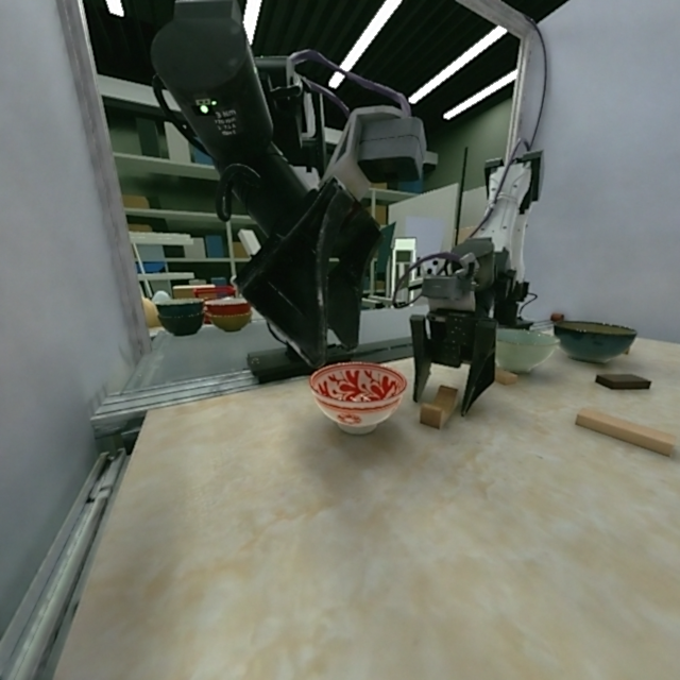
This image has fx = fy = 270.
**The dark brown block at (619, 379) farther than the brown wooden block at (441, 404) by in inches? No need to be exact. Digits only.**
2

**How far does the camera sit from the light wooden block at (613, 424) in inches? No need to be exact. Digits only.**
12

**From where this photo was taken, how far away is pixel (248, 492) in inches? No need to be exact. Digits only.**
9

